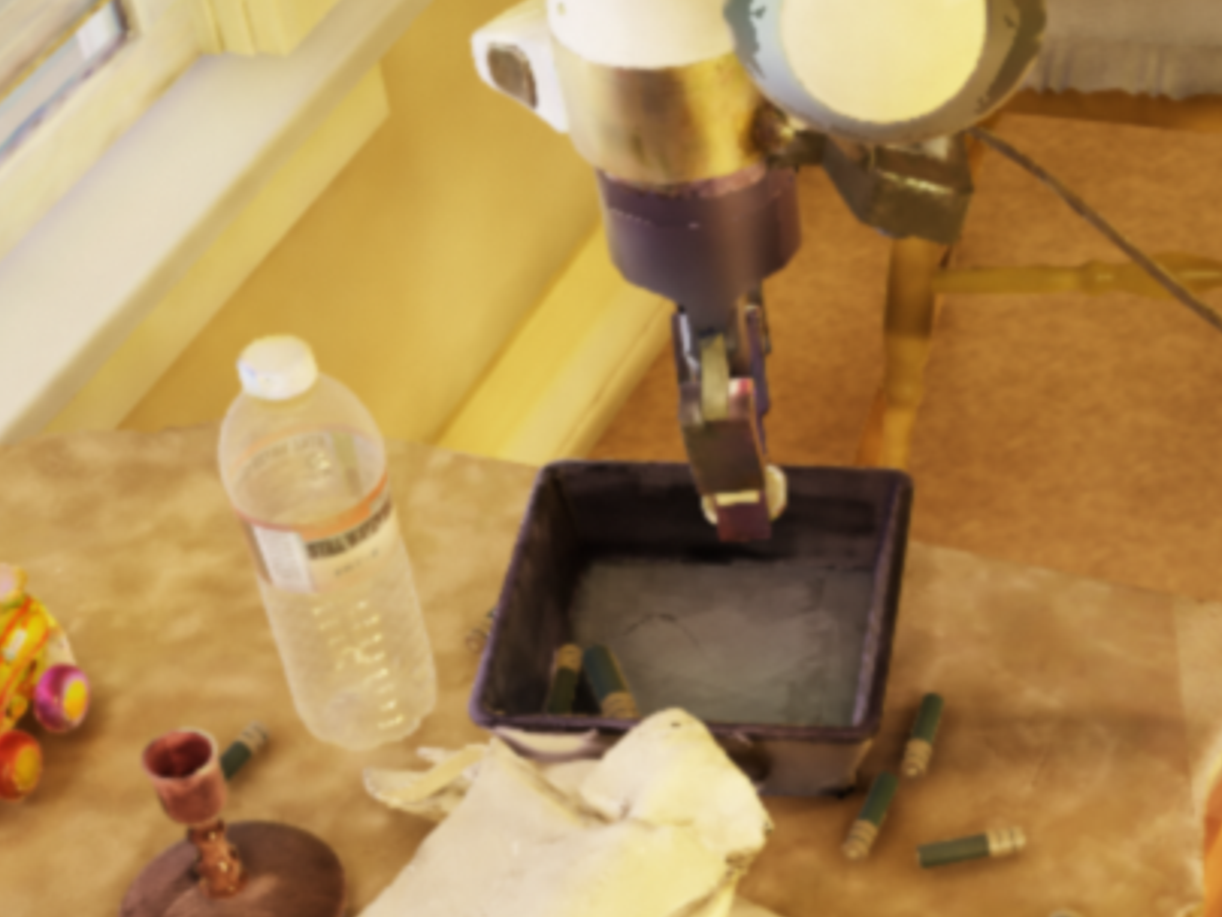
Side to side, the width of the clear bottle at <307, 467> is about 0.061 m.
In camera coordinates, the clear bottle at <307, 467> has a depth of 0.997 m.
